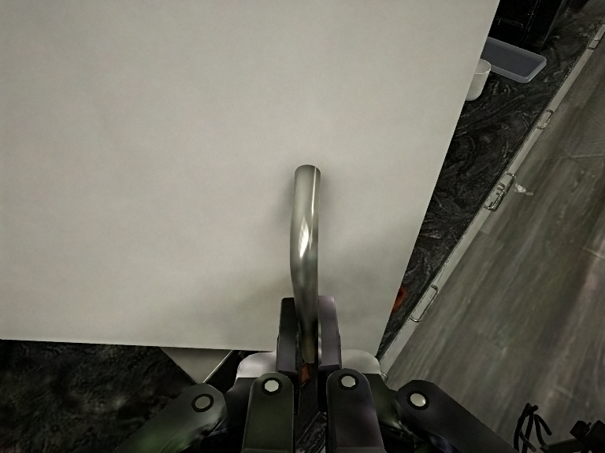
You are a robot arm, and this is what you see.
Is the point at (x=485, y=385) farther from the camera than the black container seen at (x=541, y=18), or is it the other way around? -> the point at (x=485, y=385)
From this vantage point, how far off is the point at (x=317, y=148) (centimetres)? Roughly is fine. -> 11 cm
Check: the point at (x=285, y=82) nearer than 15 cm to camera? Reply YES or NO. -> YES
Is the point at (x=424, y=104) nearer to the camera than the point at (x=376, y=332), or the other way round? -> the point at (x=424, y=104)
The point at (x=388, y=163) is how far from the camera (centimetres)? Roughly is fine. -> 11 cm
